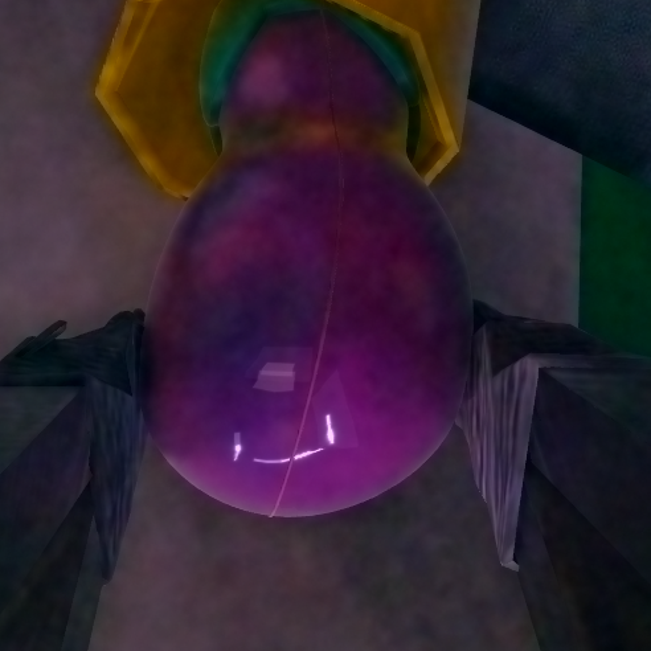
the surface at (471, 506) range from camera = 5.8 in
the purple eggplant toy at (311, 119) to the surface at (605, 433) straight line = 2.1 in
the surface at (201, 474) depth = 3.9 in
